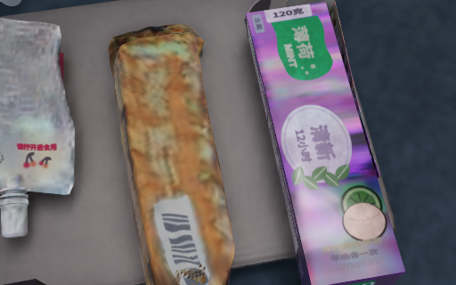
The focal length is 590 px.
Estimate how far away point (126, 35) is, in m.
0.417
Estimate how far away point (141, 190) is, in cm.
34.7
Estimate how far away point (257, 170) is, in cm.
39.6
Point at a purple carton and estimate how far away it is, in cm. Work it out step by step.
Pixel: (300, 84)
Opposite edges: (273, 153), (366, 133)
Apparent size = sqrt((366 - 273)^2 + (153 - 133)^2) = 95 px
Real size: about 6.0 cm
Depth = focal length * real size / apparent size = 590 * 6.0 / 95 = 37.3 cm
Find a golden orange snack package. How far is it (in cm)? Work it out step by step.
Pixel: (155, 77)
Opposite edges: (126, 165), (216, 151)
Apparent size = sqrt((216 - 126)^2 + (165 - 151)^2) = 91 px
Real size: about 5.6 cm
Depth = focal length * real size / apparent size = 590 * 5.6 / 91 = 36.3 cm
